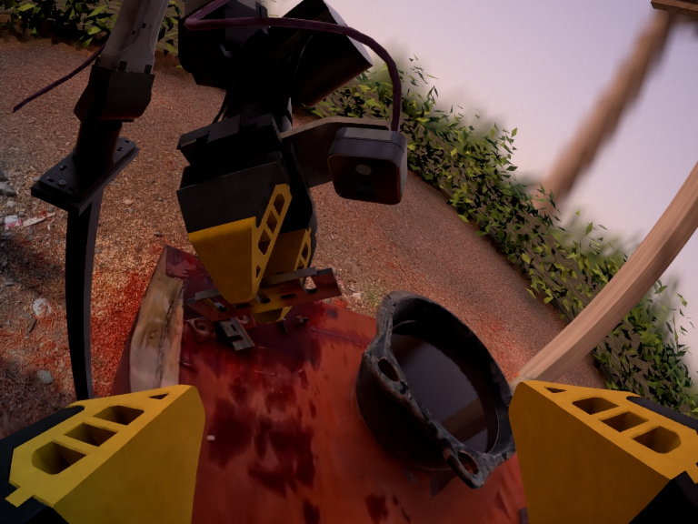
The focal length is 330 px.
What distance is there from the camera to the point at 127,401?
6.5cm

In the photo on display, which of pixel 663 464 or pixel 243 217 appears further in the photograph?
pixel 243 217

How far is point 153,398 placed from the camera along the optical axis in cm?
7.2

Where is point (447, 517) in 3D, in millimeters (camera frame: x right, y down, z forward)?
(112, 291, 289)

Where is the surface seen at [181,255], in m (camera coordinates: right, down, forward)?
(-0.210, -0.009, 0.380)

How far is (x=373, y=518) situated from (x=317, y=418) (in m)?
0.121

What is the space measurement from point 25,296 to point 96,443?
4.290 feet

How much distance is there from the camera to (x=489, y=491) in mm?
349

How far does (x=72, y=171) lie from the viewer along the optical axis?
314mm

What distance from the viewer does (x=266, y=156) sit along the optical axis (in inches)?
6.54

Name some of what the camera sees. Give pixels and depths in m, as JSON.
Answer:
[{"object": "round tub", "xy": [462, 418], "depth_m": 0.343}, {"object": "slotted metal plate", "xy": [226, 329], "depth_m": 0.324}]

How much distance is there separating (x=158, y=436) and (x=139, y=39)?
413mm

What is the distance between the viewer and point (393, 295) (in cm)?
38.2

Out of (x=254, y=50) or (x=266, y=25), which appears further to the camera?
(x=254, y=50)

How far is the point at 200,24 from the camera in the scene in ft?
0.478

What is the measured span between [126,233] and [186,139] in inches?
58.17

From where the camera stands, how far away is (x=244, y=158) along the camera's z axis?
0.553 feet

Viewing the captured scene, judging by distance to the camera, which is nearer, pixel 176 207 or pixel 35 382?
pixel 35 382
